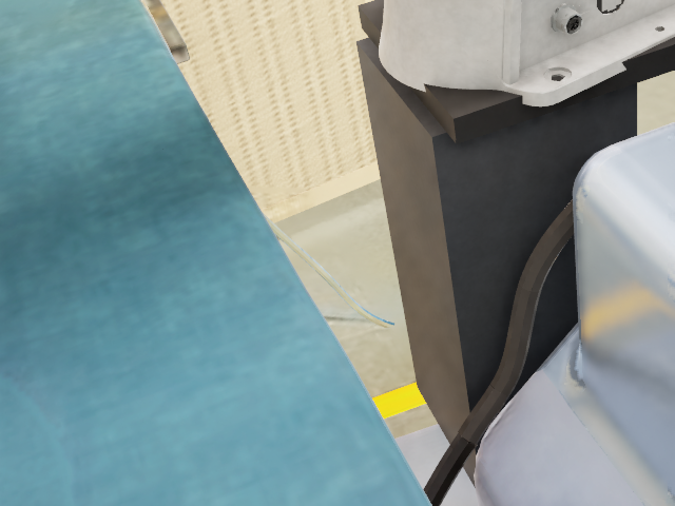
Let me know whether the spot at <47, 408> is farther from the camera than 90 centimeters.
No
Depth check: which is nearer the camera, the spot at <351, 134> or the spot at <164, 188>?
The spot at <164, 188>
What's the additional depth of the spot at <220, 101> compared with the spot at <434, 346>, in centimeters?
83.7 centimeters
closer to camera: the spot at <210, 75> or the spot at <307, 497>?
The spot at <307, 497>
